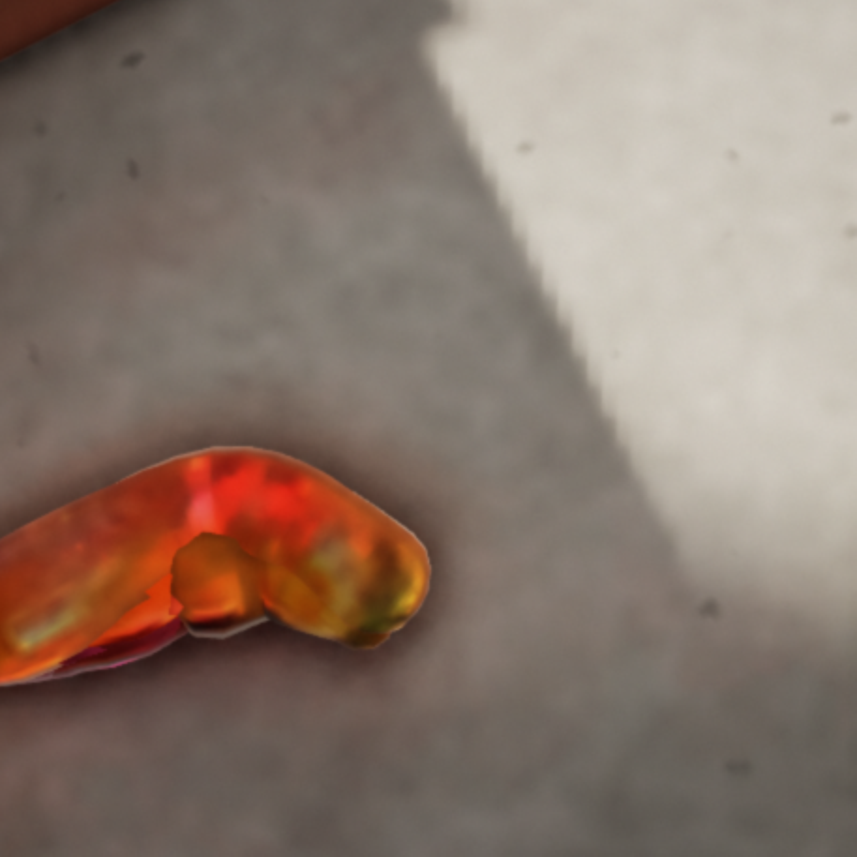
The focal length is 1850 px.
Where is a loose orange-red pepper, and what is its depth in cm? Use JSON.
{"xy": [83, 604], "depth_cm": 31.6}
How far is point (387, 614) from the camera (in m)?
0.314
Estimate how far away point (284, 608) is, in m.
0.318
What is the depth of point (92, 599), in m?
0.316
